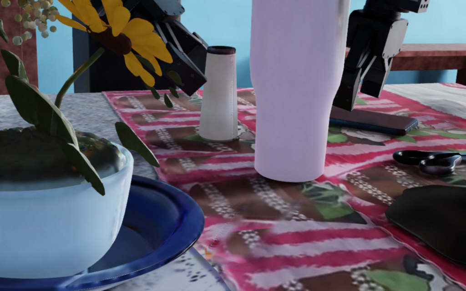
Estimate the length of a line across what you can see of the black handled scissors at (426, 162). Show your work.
True size ~ 6.5 cm
Edges: (396, 161), (458, 164)
Size in the image = sqrt((458 - 396)**2 + (164 - 161)**2) = 62 px
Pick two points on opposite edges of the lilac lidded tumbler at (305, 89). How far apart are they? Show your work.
True size ~ 7.6 cm
Edges: (253, 88), (336, 91)
Size in the image = sqrt((336 - 253)**2 + (91 - 88)**2) = 83 px
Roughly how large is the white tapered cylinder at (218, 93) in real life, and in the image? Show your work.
True size ~ 10.6 cm
Edges: (218, 46), (218, 141)
Size in the image = 141 - 46 = 95 px
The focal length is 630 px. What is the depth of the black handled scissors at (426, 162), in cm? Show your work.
Distance from the camera = focal length * true size / size in the image = 630 * 6.5 / 62 = 66.0 cm
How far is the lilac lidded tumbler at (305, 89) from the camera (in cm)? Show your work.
Distance from the camera = focal length * true size / size in the image = 630 * 7.6 / 83 = 57.7 cm
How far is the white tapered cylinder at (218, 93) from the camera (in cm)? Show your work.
Distance from the camera = focal length * true size / size in the image = 630 * 10.6 / 95 = 70.3 cm
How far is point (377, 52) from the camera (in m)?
0.76
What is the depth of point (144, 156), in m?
0.39
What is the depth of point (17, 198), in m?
0.33
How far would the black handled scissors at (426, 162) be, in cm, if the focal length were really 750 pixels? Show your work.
Distance from the camera = focal length * true size / size in the image = 750 * 6.5 / 62 = 78.6 cm
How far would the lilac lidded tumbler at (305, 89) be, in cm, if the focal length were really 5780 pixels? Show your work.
Distance from the camera = focal length * true size / size in the image = 5780 * 7.6 / 83 = 529.3 cm
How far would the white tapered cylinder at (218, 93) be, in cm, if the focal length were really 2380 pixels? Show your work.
Distance from the camera = focal length * true size / size in the image = 2380 * 10.6 / 95 = 265.6 cm
